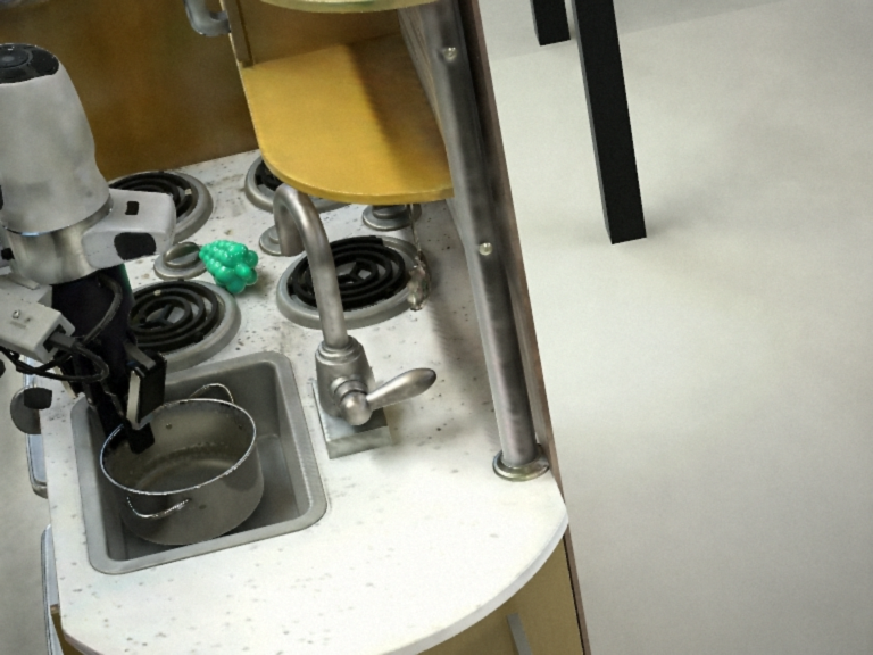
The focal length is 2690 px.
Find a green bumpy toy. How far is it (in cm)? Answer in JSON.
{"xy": [227, 265], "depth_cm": 231.1}
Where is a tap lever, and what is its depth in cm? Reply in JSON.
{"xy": [355, 391], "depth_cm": 208.4}
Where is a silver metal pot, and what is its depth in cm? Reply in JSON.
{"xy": [154, 500], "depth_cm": 211.5}
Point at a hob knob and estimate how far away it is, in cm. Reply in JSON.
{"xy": [177, 256], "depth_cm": 237.4}
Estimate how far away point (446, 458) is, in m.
2.08
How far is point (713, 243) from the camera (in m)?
3.33
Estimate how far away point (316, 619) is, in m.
1.94
